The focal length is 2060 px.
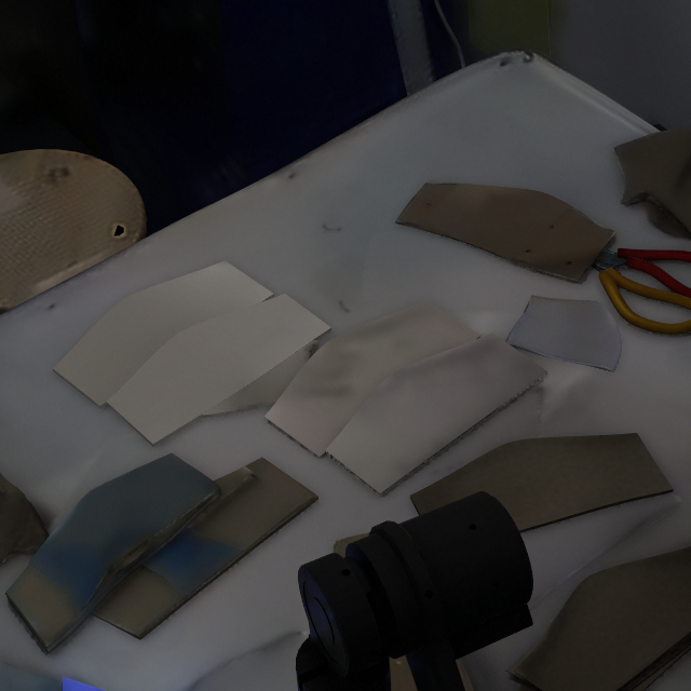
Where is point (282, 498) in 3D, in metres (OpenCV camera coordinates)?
(-0.051, 0.124, 1.669)

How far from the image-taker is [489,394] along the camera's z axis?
174.3 cm

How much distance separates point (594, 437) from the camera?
170.3 cm

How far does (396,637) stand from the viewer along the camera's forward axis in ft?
3.21

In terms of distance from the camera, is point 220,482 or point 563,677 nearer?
point 563,677

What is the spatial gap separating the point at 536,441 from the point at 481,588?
2.389ft

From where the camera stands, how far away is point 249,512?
1.66 metres

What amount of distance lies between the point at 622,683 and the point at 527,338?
0.38 metres

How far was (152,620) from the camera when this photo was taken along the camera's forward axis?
1.58 meters

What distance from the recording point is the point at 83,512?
1.65 meters

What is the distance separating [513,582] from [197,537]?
683 millimetres

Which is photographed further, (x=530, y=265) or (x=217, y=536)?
(x=530, y=265)

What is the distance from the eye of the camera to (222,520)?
1655mm

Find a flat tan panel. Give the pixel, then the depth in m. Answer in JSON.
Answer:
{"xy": [507, 220], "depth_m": 1.908}

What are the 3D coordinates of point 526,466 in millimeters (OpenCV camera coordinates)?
(148, 99, 1683)

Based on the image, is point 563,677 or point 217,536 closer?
point 563,677

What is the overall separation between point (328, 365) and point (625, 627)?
0.37m

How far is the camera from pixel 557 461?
1686mm
